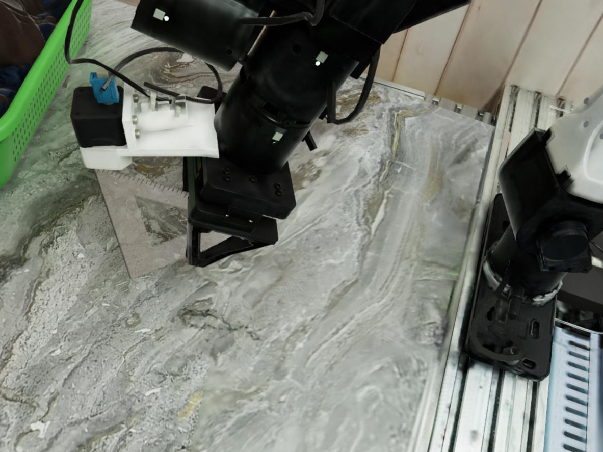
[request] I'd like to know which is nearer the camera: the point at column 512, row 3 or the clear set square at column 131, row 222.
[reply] the clear set square at column 131, row 222
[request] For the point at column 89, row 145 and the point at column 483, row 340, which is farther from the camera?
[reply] the point at column 483, row 340
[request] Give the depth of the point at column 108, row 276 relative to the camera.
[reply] 50 cm
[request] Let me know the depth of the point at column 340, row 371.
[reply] 47 cm
